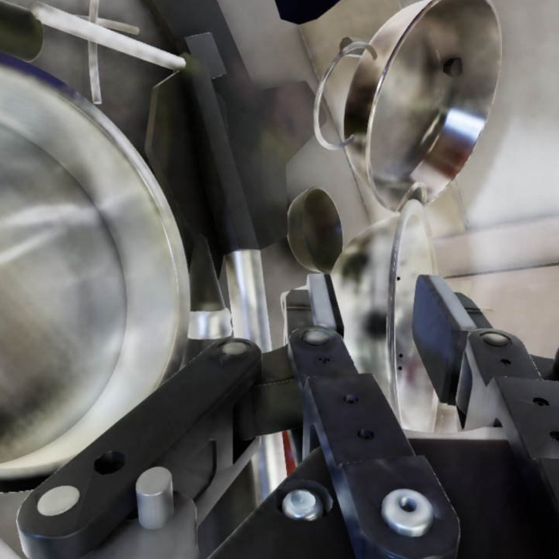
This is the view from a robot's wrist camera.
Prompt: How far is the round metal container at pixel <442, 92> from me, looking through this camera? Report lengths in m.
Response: I'd say 0.242 metres.

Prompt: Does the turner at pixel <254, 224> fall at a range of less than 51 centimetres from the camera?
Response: Yes

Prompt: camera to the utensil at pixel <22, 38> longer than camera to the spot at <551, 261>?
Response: No

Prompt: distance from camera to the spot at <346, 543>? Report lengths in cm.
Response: Maybe 7.3 centimetres.

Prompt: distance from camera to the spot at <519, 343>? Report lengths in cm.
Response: The camera is 12.1 centimetres from the spot at <519, 343>.

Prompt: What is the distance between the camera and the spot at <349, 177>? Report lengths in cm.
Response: Somewhere near 32.1 centimetres.

